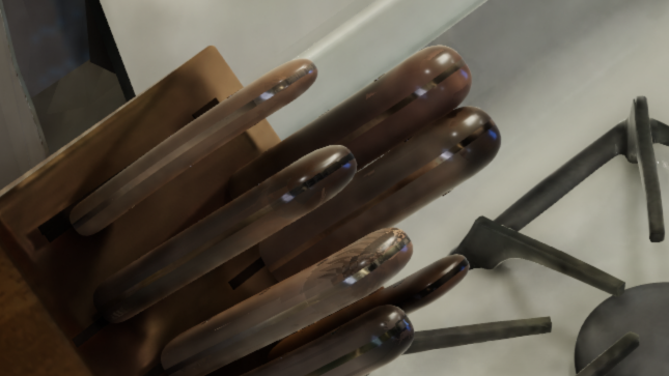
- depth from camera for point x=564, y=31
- 144.4 cm.
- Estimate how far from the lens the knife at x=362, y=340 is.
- 92.7 cm.
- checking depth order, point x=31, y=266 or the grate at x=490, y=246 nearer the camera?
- Point x=31, y=266.
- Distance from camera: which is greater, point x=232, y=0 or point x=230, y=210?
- Point x=232, y=0.
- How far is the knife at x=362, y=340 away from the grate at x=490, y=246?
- 41.2 cm.
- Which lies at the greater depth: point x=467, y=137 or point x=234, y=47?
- Point x=234, y=47.
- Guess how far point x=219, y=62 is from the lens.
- 105.6 cm.
